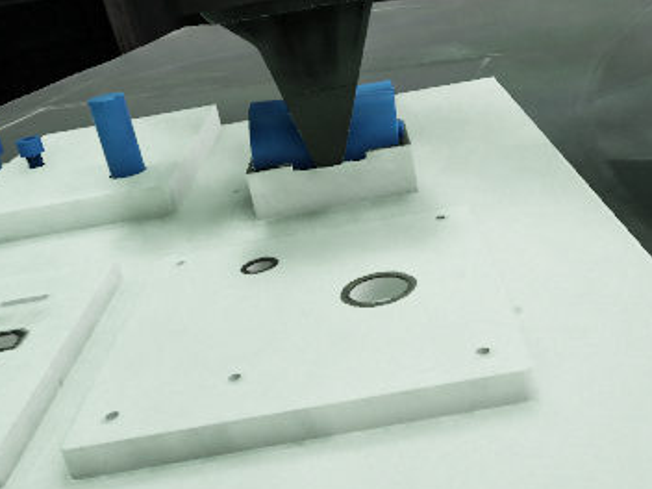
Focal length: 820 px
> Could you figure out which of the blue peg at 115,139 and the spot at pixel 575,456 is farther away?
The blue peg at 115,139 is farther.
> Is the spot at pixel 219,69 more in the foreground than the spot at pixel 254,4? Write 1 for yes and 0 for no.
0
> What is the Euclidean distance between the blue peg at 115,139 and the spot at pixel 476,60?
Estimated: 29.7cm.
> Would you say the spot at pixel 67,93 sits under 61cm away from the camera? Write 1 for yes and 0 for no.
0
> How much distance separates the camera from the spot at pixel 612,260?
I'd estimate 24.1cm.
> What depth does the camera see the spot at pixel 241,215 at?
Looks like 34.4cm.
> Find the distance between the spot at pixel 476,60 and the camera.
Depth: 57.8cm.
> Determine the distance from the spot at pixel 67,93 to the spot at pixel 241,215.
Estimated: 48.7cm.
